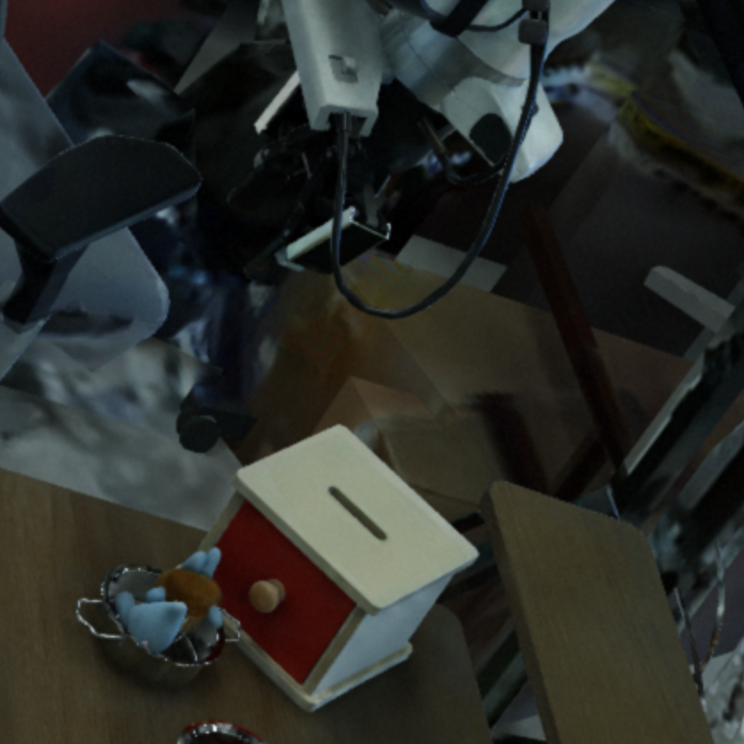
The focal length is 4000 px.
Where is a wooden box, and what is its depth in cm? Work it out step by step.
Position in the image: (290, 554)
Opposite edges: (241, 651), (401, 479)
Span in the image = √((401 - 241)² + (651 - 479)²) = 235 px
Real span ≈ 18.2 cm
Depth = focal length · real span / span in the image = 4000 · 18.2 / 235 = 309.8 cm
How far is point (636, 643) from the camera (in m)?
2.96
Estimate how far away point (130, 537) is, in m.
2.97
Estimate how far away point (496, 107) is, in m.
2.38
